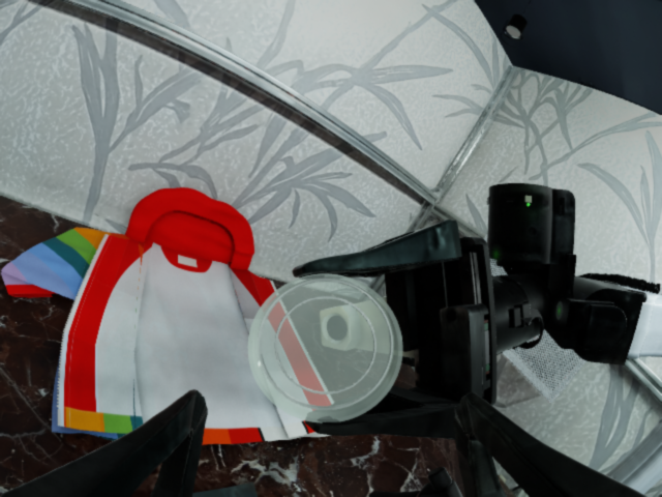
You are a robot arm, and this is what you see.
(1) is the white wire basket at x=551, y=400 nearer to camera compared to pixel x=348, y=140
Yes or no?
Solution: yes
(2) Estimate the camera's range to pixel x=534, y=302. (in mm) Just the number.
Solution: 179
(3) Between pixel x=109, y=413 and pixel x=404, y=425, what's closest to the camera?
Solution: pixel x=404, y=425
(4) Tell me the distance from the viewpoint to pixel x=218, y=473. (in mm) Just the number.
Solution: 237
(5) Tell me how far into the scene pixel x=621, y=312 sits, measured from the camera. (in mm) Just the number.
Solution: 134
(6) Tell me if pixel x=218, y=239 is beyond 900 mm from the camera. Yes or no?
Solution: no
